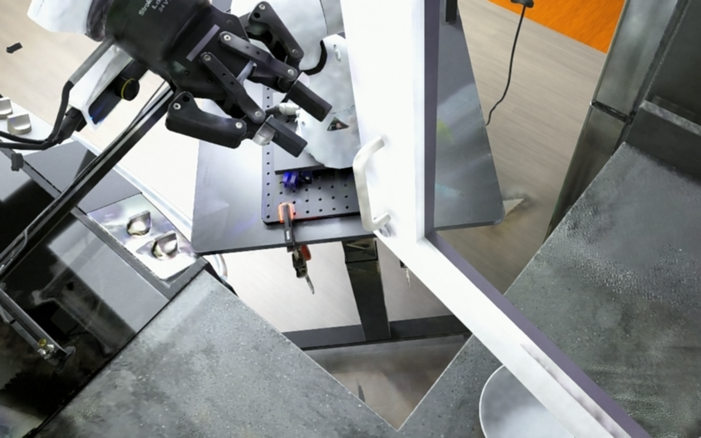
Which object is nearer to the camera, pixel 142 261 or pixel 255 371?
pixel 255 371

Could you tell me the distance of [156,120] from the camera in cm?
121.5

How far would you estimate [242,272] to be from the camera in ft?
6.86

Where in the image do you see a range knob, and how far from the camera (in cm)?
(15, 125), 134.5 cm

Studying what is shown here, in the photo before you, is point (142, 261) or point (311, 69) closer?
point (311, 69)

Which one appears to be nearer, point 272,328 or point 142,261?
point 272,328

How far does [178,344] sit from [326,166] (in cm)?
42.2

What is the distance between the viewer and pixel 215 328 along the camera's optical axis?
41.58 inches

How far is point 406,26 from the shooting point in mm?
313

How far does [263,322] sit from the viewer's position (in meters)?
1.05

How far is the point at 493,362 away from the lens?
3.204 ft

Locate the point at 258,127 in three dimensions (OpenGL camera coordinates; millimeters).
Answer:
(-72, 72, -477)

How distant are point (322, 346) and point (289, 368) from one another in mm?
833

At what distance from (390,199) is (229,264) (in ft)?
5.54

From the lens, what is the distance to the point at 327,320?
196.6 centimetres

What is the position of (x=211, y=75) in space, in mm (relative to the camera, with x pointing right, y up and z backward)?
(-107, 111, -469)

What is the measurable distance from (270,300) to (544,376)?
5.356 ft

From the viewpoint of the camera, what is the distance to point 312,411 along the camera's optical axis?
0.97 metres
